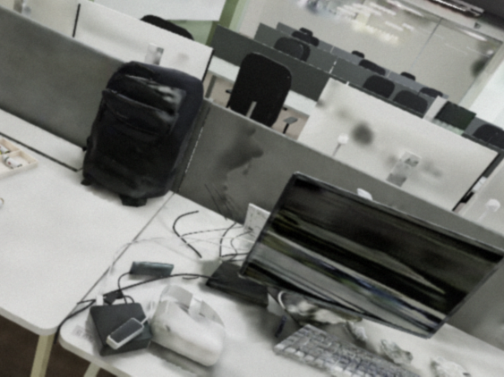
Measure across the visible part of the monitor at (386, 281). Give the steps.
Actual span ≈ 61.2 cm
Endpoints: (261, 228), (456, 311)
Span in the image = sqrt((456 - 261)^2 + (311 - 228)^2) = 212 px
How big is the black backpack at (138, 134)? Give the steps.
Actual span ≈ 47.4 cm
Endpoints: (116, 194), (163, 67)
Span in the image = sqrt((163 - 116)^2 + (194 - 67)^2) = 135 px
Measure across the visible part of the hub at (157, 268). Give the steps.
Actual span ≈ 12.1 cm
Endpoints: (130, 267), (172, 270)
Span in the image = sqrt((172 - 130)^2 + (270 - 267)^2) = 42 px
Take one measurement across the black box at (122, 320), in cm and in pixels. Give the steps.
Actual span ≈ 12.7 cm
Endpoints: (91, 331), (144, 313)
Span in the image = sqrt((144 - 91)^2 + (331 - 313)^2) = 56 px
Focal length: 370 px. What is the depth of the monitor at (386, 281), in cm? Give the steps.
Depth = focal length * actual span / span in the image = 370 * 61.2 / 212 = 106.8 cm
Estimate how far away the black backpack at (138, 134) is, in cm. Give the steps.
Depth = focal length * actual span / span in the image = 370 * 47.4 / 135 = 129.9 cm
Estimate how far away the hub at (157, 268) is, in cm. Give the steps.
Depth = focal length * actual span / span in the image = 370 * 12.1 / 42 = 106.6 cm
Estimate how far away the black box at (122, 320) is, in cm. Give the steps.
Depth = focal length * actual span / span in the image = 370 * 12.7 / 56 = 83.9 cm
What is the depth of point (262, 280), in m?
1.074
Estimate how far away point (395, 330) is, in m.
1.261
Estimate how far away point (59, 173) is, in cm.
132.1
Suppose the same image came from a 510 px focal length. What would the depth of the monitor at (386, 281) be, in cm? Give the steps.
Depth = focal length * actual span / span in the image = 510 * 61.2 / 212 = 147.2 cm
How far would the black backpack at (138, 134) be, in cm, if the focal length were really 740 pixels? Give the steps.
Depth = focal length * actual span / span in the image = 740 * 47.4 / 135 = 259.8 cm
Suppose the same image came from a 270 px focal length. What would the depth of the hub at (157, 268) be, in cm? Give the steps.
Depth = focal length * actual span / span in the image = 270 * 12.1 / 42 = 77.8 cm
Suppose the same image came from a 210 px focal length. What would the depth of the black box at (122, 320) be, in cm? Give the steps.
Depth = focal length * actual span / span in the image = 210 * 12.7 / 56 = 47.6 cm
